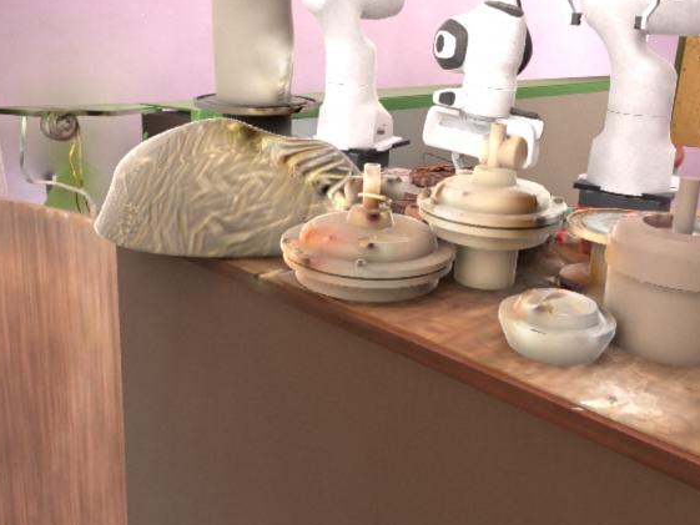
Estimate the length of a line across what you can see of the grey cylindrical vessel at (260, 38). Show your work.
Real span ≈ 10.7 cm
Edges: (212, 38), (294, 38)
Apparent span = 294 - 212 = 82 px
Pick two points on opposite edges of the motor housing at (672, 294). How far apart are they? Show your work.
Real span ≈ 16.9 cm
Edges: (659, 362), (696, 177)
Apparent span = √((696 - 659)² + (362 - 177)²) = 189 px
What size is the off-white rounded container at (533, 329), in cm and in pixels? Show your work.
Real span ≈ 9.9 cm
Edges: (499, 318), (613, 334)
Apparent span = √((613 - 499)² + (334 - 318)²) = 115 px
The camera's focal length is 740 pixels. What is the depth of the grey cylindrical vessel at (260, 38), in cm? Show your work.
Depth = focal length · real span / apparent span = 740 · 10.7 / 82 = 96.6 cm
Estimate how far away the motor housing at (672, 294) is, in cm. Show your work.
Depth = focal length · real span / apparent span = 740 · 16.9 / 189 = 66.2 cm
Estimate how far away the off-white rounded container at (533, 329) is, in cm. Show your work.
Depth = focal length · real span / apparent span = 740 · 9.9 / 115 = 63.7 cm
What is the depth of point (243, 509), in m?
0.938
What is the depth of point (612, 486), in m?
0.565
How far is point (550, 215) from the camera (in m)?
0.771
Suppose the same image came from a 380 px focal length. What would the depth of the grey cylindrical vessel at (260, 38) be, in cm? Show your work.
Depth = focal length · real span / apparent span = 380 · 10.7 / 82 = 49.6 cm
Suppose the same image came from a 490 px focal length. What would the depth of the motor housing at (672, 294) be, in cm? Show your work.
Depth = focal length · real span / apparent span = 490 · 16.9 / 189 = 43.8 cm
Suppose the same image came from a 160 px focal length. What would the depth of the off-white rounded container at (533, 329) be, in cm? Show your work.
Depth = focal length · real span / apparent span = 160 · 9.9 / 115 = 13.8 cm
